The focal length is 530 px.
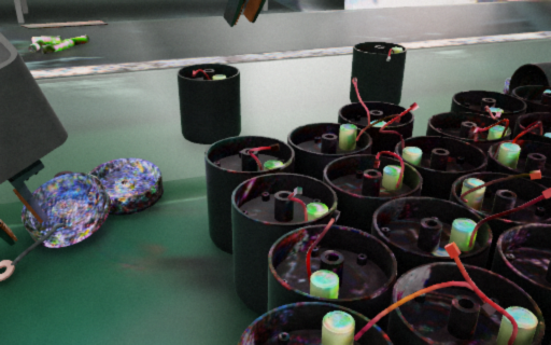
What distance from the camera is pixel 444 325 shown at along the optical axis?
286mm

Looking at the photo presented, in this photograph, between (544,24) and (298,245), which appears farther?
(544,24)

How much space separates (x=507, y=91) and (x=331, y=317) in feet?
2.21

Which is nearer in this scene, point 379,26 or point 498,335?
point 498,335

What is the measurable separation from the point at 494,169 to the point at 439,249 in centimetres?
12.3

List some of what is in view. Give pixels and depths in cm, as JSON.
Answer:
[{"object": "speckled round disc", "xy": [67, 194], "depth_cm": 49.2}, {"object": "conveyor side rail", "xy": [158, 64], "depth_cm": 97.1}]

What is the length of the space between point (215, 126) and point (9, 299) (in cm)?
30.4

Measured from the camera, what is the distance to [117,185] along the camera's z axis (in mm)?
523

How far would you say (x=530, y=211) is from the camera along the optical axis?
1.292ft

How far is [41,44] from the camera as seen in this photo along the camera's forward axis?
3.619ft

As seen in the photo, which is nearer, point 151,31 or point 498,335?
point 498,335

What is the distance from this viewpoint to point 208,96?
0.61 m

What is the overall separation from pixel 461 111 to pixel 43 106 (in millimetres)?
402

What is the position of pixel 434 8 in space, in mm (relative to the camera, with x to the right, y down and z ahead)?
(477, -494, 1597)

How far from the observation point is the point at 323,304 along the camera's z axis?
0.902ft

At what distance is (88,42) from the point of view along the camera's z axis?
1.16 m

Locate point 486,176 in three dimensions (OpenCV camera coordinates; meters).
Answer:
(0.165, 0.003, 0.413)

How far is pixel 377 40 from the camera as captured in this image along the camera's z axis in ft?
3.95
